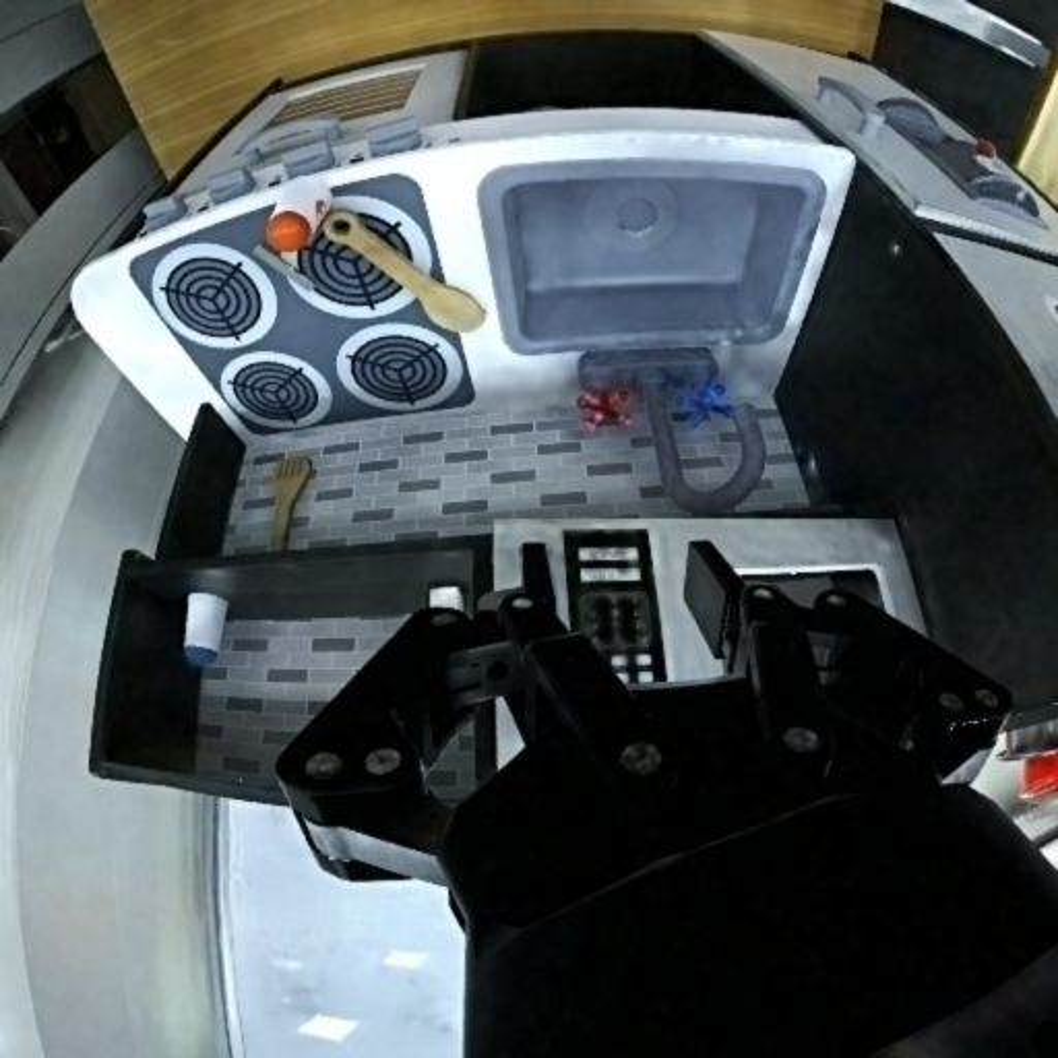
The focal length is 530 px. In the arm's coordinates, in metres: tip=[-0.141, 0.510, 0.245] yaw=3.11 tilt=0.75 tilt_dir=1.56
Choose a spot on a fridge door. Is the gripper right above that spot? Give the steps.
Fridge door: at (953, 176)
Where the gripper would land: (552, 168)
Error right in the picture ≈ 0.313 m
Error up in the picture ≈ 0.053 m
Picture right, in the arm's axes = (cos(yaw), sin(yaw)) = (cos(3.11), sin(3.11)) = (-1.000, 0.032)
Picture up, in the arm's axes = (-sin(yaw), cos(yaw)) = (-0.032, -1.000)
Move = error right × picture right + error up × picture up = 0.313 × (-1.000, 0.032) + 0.053 × (-0.032, -1.000) = (-0.315, -0.043) m
New position = tip + move = (-0.141, 0.510) + (-0.315, -0.043) = (-0.456, 0.467) m
Distance to move = √((-0.315)² + (-0.043)²) = 0.318 m
Lined up (within 0.02 m)? 0.318 ≥ 0.02, so no
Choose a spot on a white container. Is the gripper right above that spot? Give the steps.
White container: at (207, 641)
Where the gripper would land: (552, 168)
Error right in the picture ≈ -0.287 m
Error up in the picture ≈ -0.216 m
Picture right, in the arm's axes = (cos(yaw), sin(yaw)) = (cos(3.11), sin(3.11)) = (-1.000, 0.032)
Picture up, in the arm's axes = (-sin(yaw), cos(yaw)) = (-0.032, -1.000)
Move = error right × picture right + error up × picture up = -0.287 × (-1.000, 0.032) + (-0.216) × (-0.032, -1.000) = (0.294, 0.207) m
New position = tip + move = (-0.141, 0.510) + (0.294, 0.207) = (0.153, 0.717) m
Distance to move = √(0.294² + 0.207²) = 0.360 m
Lined up (within 0.02 m)? 0.360 ≥ 0.02, so no
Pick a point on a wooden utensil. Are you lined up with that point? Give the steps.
Wooden utensil: at (441, 298)
Where the gripper would land: (552, 168)
Error right in the picture ≈ -0.085 m
Error up in the picture ≈ -0.107 m
Picture right, in the arm's axes = (cos(yaw), sin(yaw)) = (cos(3.11), sin(3.11)) = (-1.000, 0.032)
Picture up, in the arm's axes = (-sin(yaw), cos(yaw)) = (-0.032, -1.000)
Move = error right × picture right + error up × picture up = -0.085 × (-1.000, 0.032) + (-0.107) × (-0.032, -1.000) = (0.088, 0.104) m
New position = tip + move = (-0.141, 0.510) + (0.088, 0.104) = (-0.053, 0.614) m
Distance to move = √(0.088² + 0.104²) = 0.136 m
Lined up (within 0.02 m)? 0.136 ≥ 0.02, so no
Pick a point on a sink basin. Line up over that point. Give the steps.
Sink basin: at (697, 228)
Where the gripper would land: (552, 168)
Error right in the picture ≈ 0.137 m
Error up in the picture ≈ -0.085 m
Picture right, in the arm's axes = (cos(yaw), sin(yaw)) = (cos(3.11), sin(3.11)) = (-1.000, 0.032)
Picture up, in the arm's axes = (-sin(yaw), cos(yaw)) = (-0.032, -1.000)
Move = error right × picture right + error up × picture up = 0.137 × (-1.000, 0.032) + (-0.085) × (-0.032, -1.000) = (-0.134, 0.089) m
New position = tip + move = (-0.141, 0.510) + (-0.134, 0.089) = (-0.275, 0.599) m
Distance to move = √((-0.134)² + 0.089²) = 0.161 m
Lined up to begin with (within 0.02 m)? 0.161 ≥ 0.02, so no
